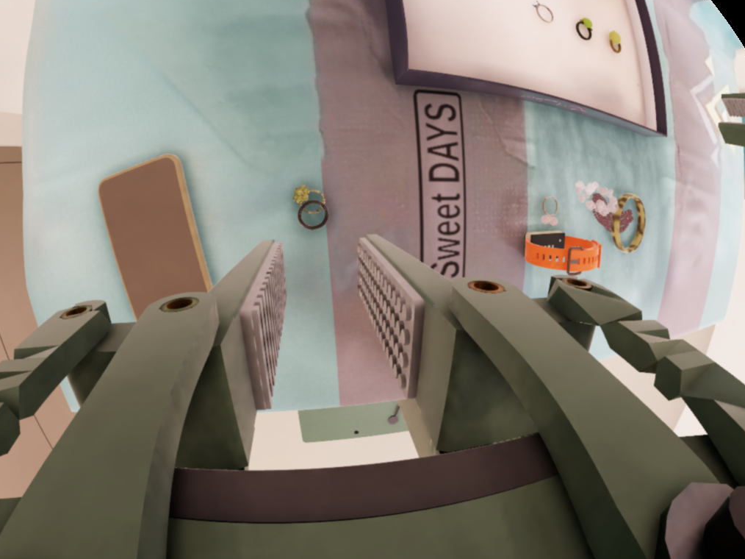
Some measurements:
Query: In the direction the gripper is pointing, how far off is the pale pink bead bracelet near x=593, y=186? In mm, please.
Result: 128 mm.
Query: In the direction the gripper is pointing, how far off is the orange smartwatch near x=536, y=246? In mm, please.
Result: 100 mm.
Query: In the direction the gripper is pointing, how far off is the spot at pixel x=522, y=27? In mm, please.
Result: 134 mm.
Query: In the direction the gripper is pointing, how far off is the brown mottled bangle? In mm, please.
Result: 124 mm.
Query: In the direction the gripper is pointing, how far off is the spot at pixel x=536, y=70? In mm, please.
Result: 134 mm.
Query: In the direction the gripper is pointing, how far off is the spot at pixel x=624, y=111? In mm, please.
Result: 134 mm.
